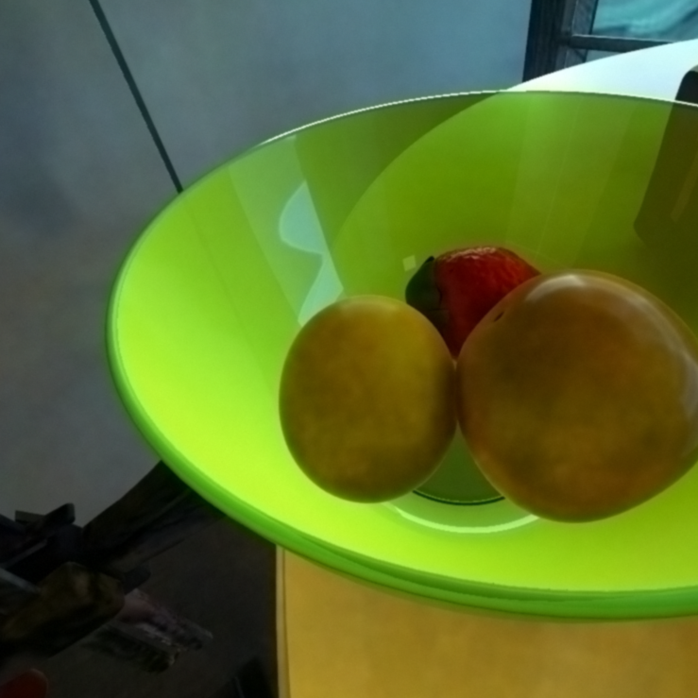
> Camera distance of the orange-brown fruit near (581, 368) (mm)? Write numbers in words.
Eighty-one millimetres.
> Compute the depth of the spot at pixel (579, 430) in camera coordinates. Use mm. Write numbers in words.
Eighty-one millimetres.
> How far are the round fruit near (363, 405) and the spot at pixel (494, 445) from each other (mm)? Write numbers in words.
Thirty-one millimetres.
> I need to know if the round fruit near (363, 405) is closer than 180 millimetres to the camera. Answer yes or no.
Yes.
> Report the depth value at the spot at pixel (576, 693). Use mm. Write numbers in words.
Ninety-five millimetres.
